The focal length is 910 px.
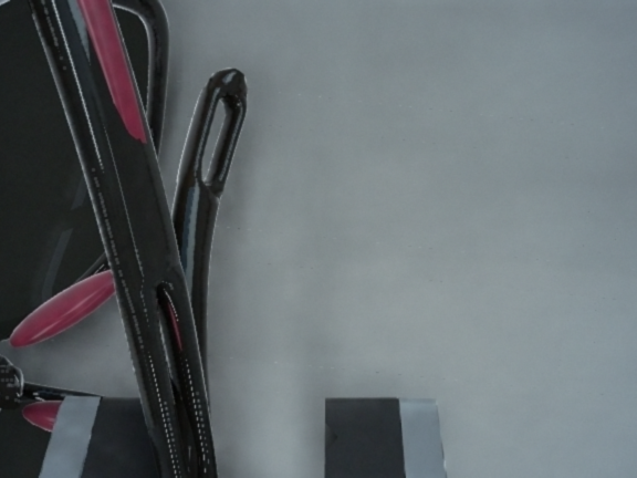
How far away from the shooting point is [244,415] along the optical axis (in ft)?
0.54

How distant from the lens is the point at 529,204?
0.508ft

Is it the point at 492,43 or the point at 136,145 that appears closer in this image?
the point at 136,145

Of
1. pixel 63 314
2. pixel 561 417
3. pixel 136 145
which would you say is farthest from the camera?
pixel 561 417

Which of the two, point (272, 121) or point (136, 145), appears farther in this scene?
point (272, 121)

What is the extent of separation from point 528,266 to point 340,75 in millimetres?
46

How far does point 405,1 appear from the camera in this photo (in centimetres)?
14.6

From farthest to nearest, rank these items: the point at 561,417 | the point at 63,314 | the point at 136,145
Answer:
1. the point at 561,417
2. the point at 63,314
3. the point at 136,145

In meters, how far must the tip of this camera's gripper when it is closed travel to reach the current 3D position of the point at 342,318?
0.04

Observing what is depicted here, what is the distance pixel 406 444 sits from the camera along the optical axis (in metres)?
0.11

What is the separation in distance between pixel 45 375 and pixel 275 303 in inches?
1.71

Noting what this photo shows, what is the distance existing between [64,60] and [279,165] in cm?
6.1

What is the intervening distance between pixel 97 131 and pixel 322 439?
3.48 inches

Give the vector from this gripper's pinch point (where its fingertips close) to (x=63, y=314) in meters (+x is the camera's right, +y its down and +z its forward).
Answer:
(-0.031, -0.013, 0.017)

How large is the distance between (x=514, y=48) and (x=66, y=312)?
0.08 meters

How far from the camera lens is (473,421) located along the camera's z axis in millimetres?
166

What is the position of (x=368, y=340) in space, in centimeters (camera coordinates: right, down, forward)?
(0.9, 1.8, 16.1)

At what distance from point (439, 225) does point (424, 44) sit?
0.100ft

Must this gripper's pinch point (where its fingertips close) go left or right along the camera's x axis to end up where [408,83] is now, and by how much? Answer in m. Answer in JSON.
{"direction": "right", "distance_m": 0.024}

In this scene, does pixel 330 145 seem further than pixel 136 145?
Yes

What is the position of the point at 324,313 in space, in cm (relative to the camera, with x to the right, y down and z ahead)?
(0.1, 1.3, 16.0)

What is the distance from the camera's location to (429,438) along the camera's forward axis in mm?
112

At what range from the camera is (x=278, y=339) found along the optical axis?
6.35 inches

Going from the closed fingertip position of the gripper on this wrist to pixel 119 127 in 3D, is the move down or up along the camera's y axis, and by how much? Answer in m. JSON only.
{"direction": "up", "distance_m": 0.037}

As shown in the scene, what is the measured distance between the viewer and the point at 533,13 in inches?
5.76

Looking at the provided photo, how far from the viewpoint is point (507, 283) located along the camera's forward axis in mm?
159

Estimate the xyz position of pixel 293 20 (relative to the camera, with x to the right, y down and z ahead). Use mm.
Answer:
(-4, -35, 147)
